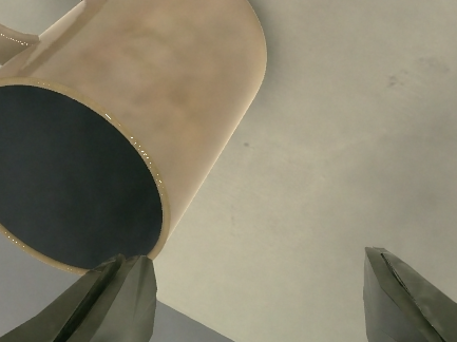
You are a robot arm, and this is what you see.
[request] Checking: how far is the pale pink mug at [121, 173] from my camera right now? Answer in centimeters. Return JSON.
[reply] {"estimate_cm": 33.1}
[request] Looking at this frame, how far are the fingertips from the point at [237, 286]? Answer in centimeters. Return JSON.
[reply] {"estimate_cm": 31.3}
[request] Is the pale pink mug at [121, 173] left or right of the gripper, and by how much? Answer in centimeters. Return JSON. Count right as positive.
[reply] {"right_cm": -5.4}
